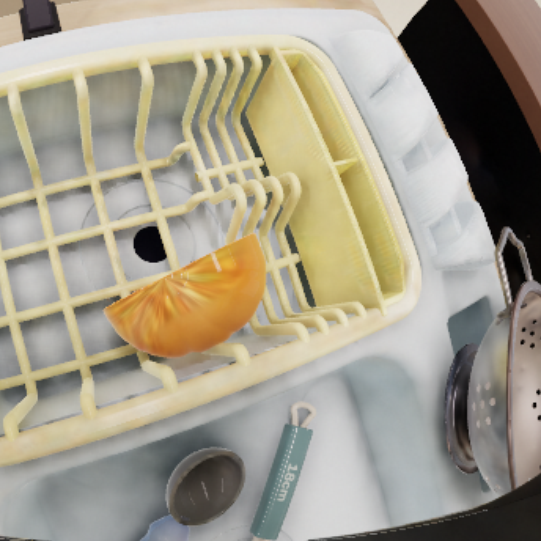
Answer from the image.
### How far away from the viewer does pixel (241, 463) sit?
Approx. 171 mm

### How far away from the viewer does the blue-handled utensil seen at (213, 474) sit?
Approx. 179 mm

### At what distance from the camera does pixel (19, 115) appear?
Approx. 121 mm

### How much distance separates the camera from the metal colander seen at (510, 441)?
Approx. 115 mm

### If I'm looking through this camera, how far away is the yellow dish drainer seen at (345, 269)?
Approx. 164 mm

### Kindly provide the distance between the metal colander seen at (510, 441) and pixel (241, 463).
Approx. 112 mm

